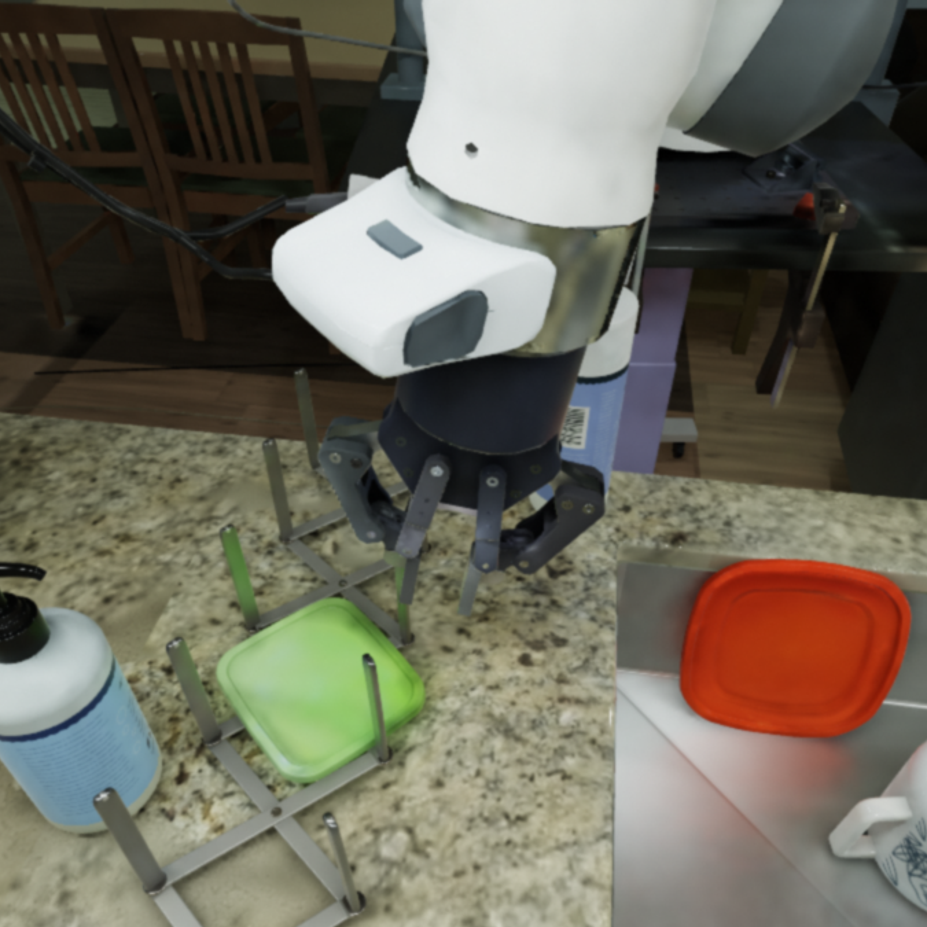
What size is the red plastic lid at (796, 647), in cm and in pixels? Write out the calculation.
True size ≈ 16.5 cm
Edge pixels: (685, 632), (902, 663)
Size in pixels = √((902 - 685)² + (663 - 632)²) = 219 px
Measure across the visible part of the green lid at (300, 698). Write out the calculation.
True size ≈ 10.1 cm
Edge pixels: (248, 733), (388, 640)
Size in pixels = √((388 - 248)² + (733 - 640)²) = 168 px
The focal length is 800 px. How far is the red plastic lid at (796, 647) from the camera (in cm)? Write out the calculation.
Distance = focal length · true size / size in pixels = 800 · 16.5 / 219 = 60.3 cm
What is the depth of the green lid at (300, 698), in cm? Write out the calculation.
Distance = focal length · true size / size in pixels = 800 · 10.1 / 168 = 48.1 cm
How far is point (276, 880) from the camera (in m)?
0.42
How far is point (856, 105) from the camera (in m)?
1.02
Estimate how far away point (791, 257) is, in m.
0.72
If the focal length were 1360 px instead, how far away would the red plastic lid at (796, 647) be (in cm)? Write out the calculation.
Distance = focal length · true size / size in pixels = 1360 · 16.5 / 219 = 102.5 cm
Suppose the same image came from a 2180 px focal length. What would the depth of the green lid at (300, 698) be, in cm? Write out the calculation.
Distance = focal length · true size / size in pixels = 2180 · 10.1 / 168 = 131.1 cm
